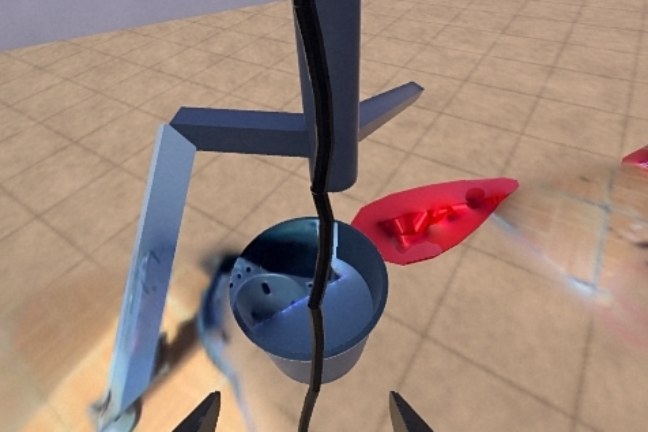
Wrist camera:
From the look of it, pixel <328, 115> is 11.1 cm from the camera.
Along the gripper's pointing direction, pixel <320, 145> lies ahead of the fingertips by 1.1 cm.
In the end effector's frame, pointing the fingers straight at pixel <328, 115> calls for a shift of 0.7 cm right and 8.7 cm up.
